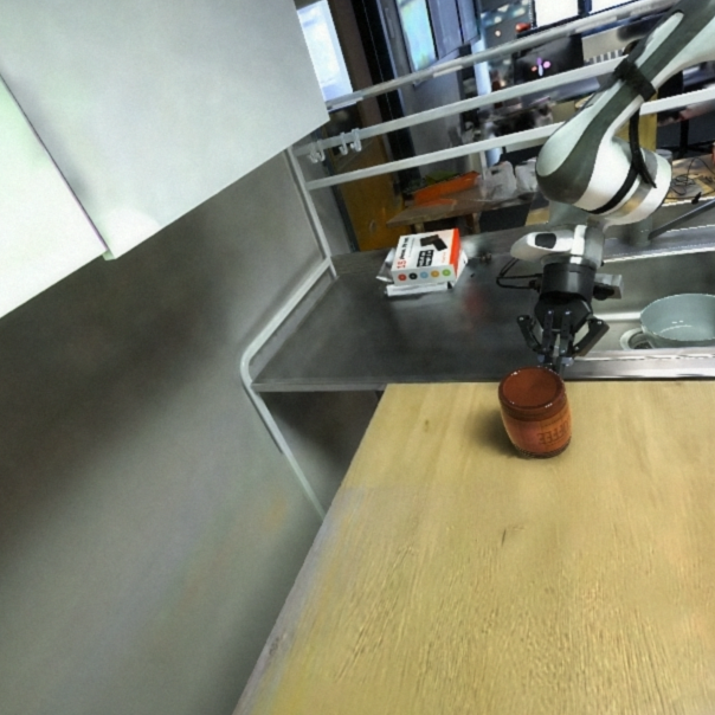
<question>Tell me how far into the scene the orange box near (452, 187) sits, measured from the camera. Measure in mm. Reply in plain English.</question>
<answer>The camera is separated from the orange box near (452, 187) by 1955 mm.</answer>
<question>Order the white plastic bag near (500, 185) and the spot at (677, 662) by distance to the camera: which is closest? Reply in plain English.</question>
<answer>Comparing the white plastic bag near (500, 185) and the spot at (677, 662), the smaller distance from the camera belongs to the spot at (677, 662).</answer>
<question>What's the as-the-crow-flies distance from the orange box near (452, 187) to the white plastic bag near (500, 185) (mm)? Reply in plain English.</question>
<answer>Between the orange box near (452, 187) and the white plastic bag near (500, 185), the distance is 284 mm.</answer>
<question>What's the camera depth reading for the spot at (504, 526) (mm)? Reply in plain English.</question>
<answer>The spot at (504, 526) appears at a camera distance of 608 mm.</answer>
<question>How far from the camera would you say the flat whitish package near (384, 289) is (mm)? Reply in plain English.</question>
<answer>Measured from the camera, the flat whitish package near (384, 289) is 1248 mm away.</answer>
